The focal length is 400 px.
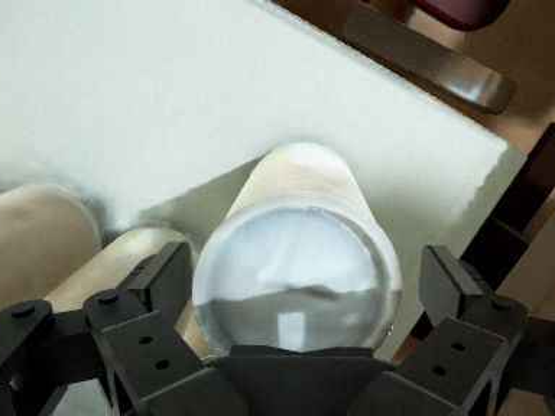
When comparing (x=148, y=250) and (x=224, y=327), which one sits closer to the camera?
(x=224, y=327)

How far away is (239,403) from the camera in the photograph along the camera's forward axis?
6.1 centimetres

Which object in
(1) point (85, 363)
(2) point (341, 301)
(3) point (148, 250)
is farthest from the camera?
(3) point (148, 250)

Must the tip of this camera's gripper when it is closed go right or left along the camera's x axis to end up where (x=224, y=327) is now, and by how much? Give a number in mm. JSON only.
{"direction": "left", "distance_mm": 29}

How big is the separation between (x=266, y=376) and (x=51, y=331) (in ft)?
0.19

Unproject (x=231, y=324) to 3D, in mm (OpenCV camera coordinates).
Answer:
(-15, 40, 137)

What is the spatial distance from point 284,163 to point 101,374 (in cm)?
10.0

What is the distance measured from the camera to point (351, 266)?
127 mm

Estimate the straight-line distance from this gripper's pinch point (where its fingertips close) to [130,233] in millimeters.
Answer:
128

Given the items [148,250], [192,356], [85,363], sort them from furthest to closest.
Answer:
[148,250]
[85,363]
[192,356]

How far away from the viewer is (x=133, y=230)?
0.24 metres

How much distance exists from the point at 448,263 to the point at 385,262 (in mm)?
21

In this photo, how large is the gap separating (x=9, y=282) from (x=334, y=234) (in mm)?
141

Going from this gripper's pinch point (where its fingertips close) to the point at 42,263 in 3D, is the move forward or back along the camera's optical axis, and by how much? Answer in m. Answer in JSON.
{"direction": "forward", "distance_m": 0.042}

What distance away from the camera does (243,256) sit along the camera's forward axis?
0.422 ft

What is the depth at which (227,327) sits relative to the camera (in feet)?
0.45

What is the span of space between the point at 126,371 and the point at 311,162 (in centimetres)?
11.4

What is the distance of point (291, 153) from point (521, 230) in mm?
926

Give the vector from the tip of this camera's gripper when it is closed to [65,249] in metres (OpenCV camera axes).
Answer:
(-0.120, 0.001, 0.060)

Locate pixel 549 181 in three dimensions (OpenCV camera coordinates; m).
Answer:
(0.623, -0.061, 0.873)

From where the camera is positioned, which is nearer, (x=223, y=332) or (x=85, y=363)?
(x=85, y=363)

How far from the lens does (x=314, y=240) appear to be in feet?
0.41

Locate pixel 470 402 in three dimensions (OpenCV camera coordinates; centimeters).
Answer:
(3.3, 3.3, 6.6)

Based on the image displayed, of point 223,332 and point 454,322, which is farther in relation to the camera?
point 223,332

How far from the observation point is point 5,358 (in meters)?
0.08

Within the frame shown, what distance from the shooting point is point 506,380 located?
0.10 m

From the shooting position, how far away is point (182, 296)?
141 millimetres
